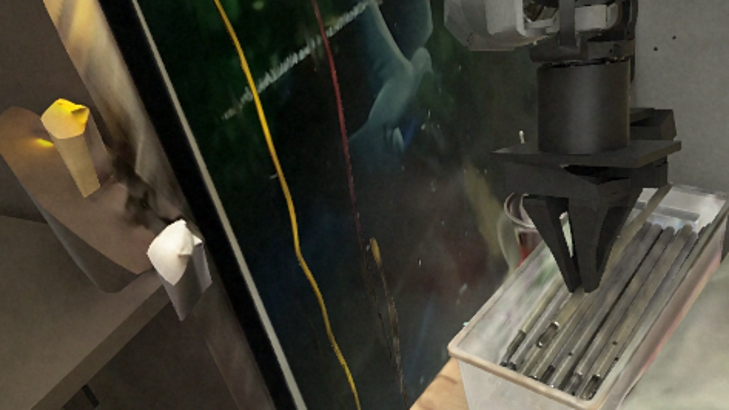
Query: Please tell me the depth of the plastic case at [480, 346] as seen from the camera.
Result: roughly 516 mm
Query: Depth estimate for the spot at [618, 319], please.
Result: roughly 536 mm
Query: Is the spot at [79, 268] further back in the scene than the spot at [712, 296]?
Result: yes
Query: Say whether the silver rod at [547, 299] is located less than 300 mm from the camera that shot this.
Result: no
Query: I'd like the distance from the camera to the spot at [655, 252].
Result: roughly 576 mm
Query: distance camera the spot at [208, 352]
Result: roughly 707 mm
